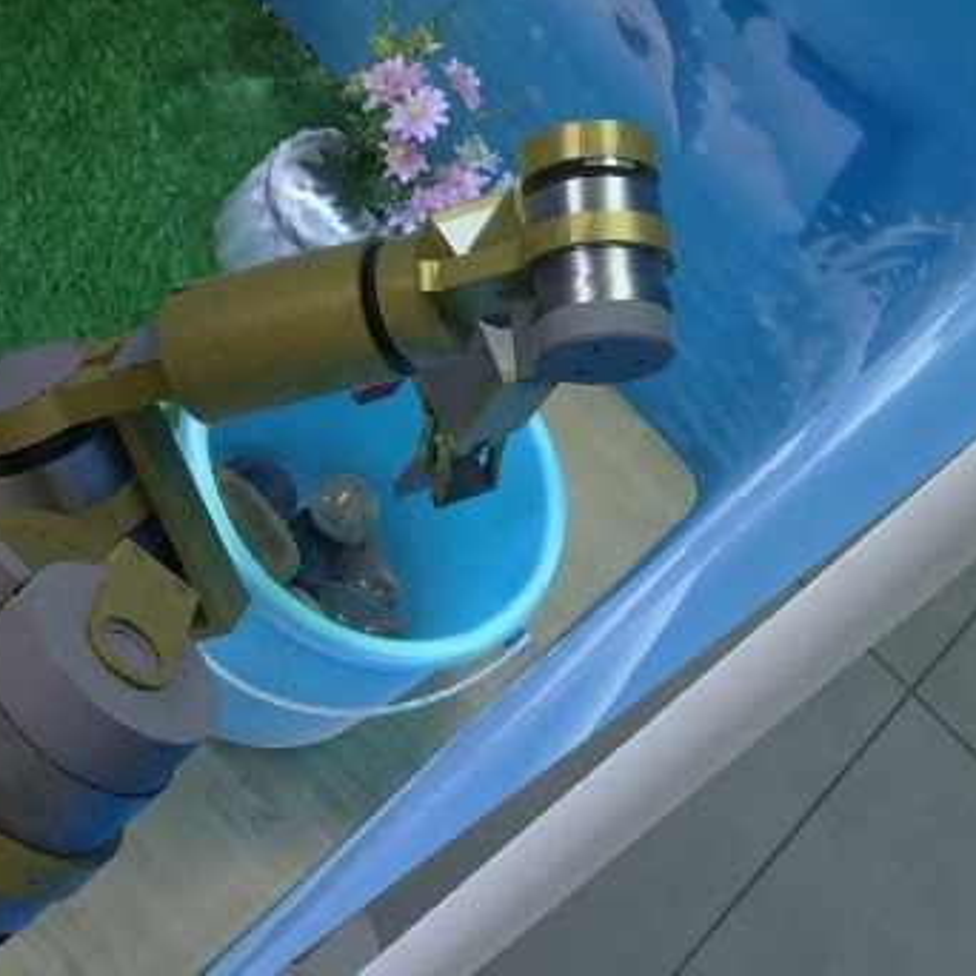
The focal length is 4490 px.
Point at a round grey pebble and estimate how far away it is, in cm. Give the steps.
Pixel: (346, 509)
Edge pixels: (311, 507), (379, 507)
Apparent span = 379 - 311 = 68 px
Physical span ≈ 3.8 cm
Distance from the camera = focal length · physical span / apparent span = 4490 · 3.8 / 68 = 250.9 cm
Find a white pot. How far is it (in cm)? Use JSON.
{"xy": [303, 206], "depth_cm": 255.3}
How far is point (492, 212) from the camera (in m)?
2.144
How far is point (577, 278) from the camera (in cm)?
195.2
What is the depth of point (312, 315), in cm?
200.4
